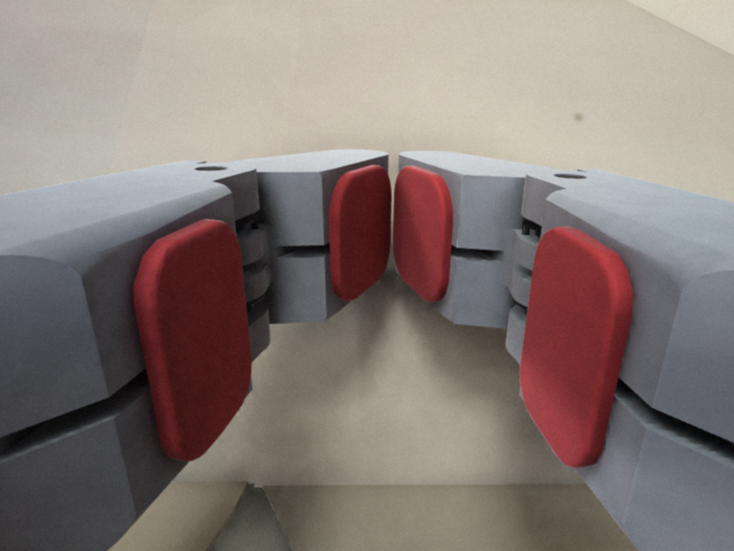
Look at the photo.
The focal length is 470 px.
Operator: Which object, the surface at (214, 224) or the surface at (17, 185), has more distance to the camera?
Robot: surface at (17, 185)
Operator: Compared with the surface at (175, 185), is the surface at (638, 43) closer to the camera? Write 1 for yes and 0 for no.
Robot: 0
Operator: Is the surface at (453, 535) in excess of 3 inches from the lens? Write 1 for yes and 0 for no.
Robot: 1
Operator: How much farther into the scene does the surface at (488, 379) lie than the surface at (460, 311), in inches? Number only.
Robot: 1.3
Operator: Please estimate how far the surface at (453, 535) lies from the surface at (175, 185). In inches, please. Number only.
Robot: 4.1
